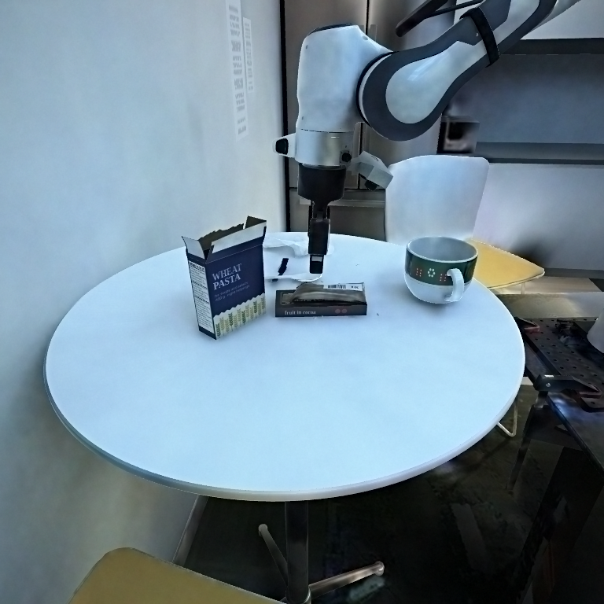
<question>Give the depth of the white crumpled tissue near x=299, y=247 relative to the camera. I need it in millimetres. Number only.</question>
<answer>945</answer>
<question>For the dark long package near x=292, y=308 and the dark blue pasta box near x=211, y=273, whose distance to the camera is larger?</question>
<answer>dark long package</answer>
<question>the depth at the brown wrapped bar near x=311, y=293, in millimetres? Number only.</question>
<answer>722</answer>
<question>Report the point-to-point distance between the brown wrapped bar near x=311, y=293 and the white crumpled tissue near x=299, y=247. I need it in millimetres. Number only.</question>
<answer>248</answer>
